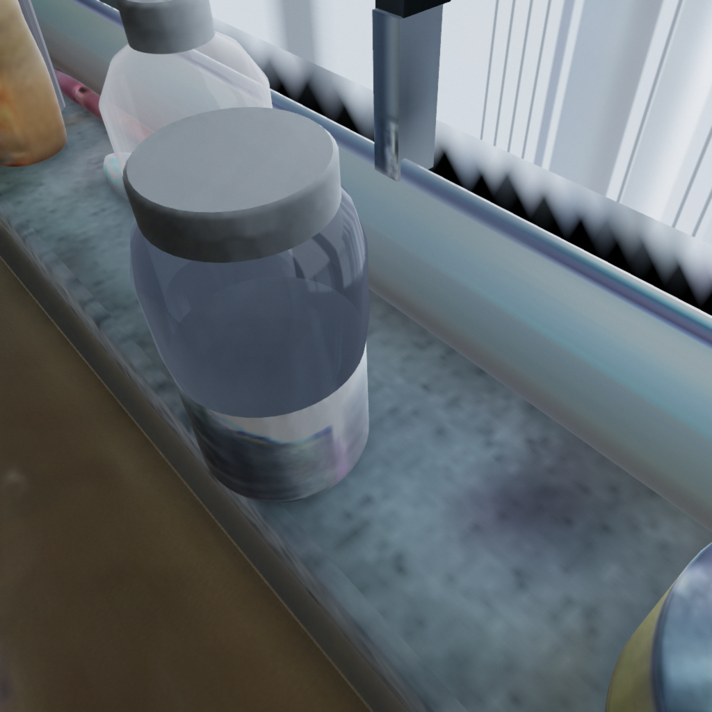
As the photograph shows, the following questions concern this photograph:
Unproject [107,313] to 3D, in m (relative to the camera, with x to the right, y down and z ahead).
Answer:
(-0.126, -0.022, 0.316)

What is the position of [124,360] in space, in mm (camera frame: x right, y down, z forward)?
(-113, 2, 303)

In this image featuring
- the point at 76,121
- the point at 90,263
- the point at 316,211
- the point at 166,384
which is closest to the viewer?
the point at 316,211

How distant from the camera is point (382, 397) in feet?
0.892

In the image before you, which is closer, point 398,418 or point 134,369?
point 398,418

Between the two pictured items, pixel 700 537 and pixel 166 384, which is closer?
pixel 700 537

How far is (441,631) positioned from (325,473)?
66 millimetres

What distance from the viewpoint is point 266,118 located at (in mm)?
181

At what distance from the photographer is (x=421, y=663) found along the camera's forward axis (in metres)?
0.197

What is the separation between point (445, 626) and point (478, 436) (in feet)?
0.258

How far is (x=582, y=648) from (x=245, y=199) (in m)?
0.171

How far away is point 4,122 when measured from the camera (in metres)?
0.391

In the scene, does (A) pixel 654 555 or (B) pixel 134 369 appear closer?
(A) pixel 654 555

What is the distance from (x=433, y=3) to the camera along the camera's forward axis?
0.270 meters

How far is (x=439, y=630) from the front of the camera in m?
0.204

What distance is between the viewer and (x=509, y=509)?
0.233 meters

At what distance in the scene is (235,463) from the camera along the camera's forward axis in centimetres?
21.8

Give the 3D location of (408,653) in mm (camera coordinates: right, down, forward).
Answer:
(17, 95, 199)

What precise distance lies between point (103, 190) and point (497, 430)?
293mm

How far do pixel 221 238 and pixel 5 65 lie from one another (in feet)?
1.037

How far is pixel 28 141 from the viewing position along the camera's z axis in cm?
40.5

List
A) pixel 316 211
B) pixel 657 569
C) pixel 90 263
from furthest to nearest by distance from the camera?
pixel 90 263, pixel 657 569, pixel 316 211
